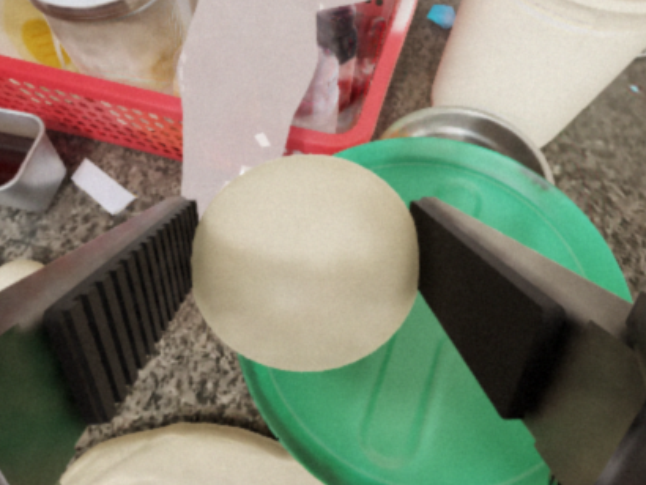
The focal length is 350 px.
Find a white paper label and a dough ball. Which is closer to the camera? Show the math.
White paper label: pixel (100, 181), depth ≈ 38.7 cm
Dough ball: pixel (334, 225), depth ≈ 8.2 cm
Compare the depths: 8.2 < 38.7
Closer to the camera: dough ball
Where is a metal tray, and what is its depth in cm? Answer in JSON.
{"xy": [3, 155], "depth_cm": 37.8}
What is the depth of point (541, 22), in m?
0.270
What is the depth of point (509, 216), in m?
0.168
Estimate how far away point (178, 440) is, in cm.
28.7
